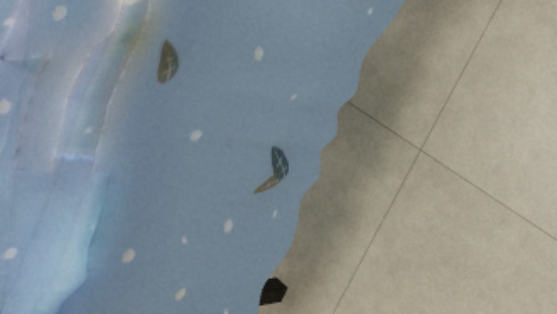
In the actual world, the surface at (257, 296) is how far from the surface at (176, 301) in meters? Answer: 0.23
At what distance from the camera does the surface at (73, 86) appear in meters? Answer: 1.07
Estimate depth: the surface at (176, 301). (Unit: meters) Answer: 1.45
